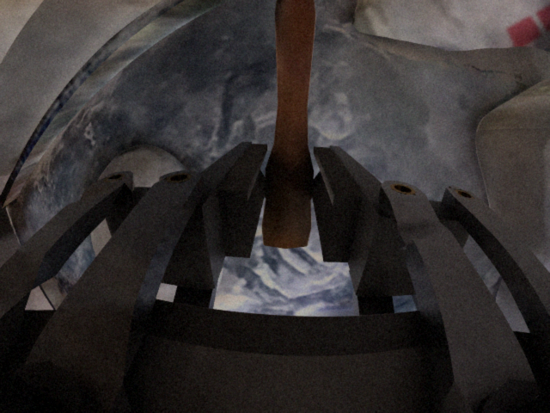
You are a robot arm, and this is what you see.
distance camera to the surface at column 498, row 172 (mm): 124
distance camera to the brown wooden utensil at column 296, row 200 (mm): 105
distance camera to the surface at column 70, row 272 (mm): 197
distance camera to the surface at column 205, row 114 (mm): 159
